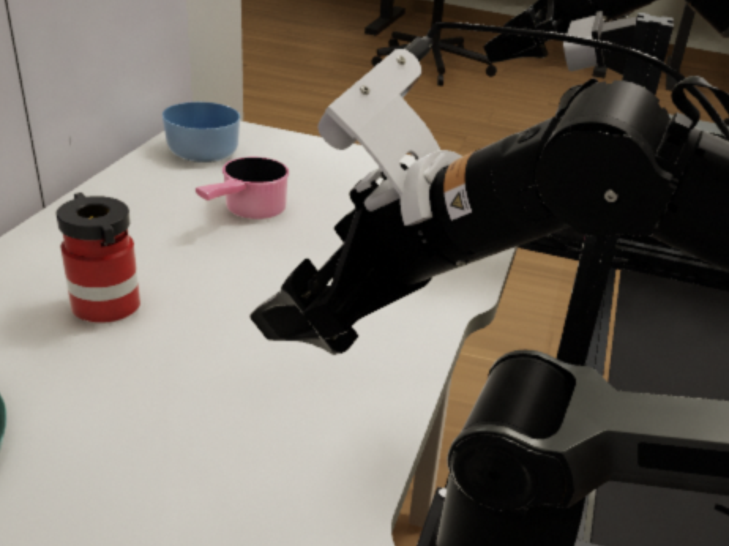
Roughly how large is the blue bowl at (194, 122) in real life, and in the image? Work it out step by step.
True size ~ 10.7 cm
Edge pixels: (164, 131), (239, 131)
Size in pixels = 239 - 164 = 75 px
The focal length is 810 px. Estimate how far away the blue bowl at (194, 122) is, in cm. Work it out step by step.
Distance = focal length * true size / size in pixels = 810 * 10.7 / 75 = 115.6 cm
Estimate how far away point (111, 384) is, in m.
0.781
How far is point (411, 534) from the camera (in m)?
1.638
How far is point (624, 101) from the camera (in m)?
0.389
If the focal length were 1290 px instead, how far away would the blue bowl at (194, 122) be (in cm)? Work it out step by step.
Distance = focal length * true size / size in pixels = 1290 * 10.7 / 75 = 184.0 cm
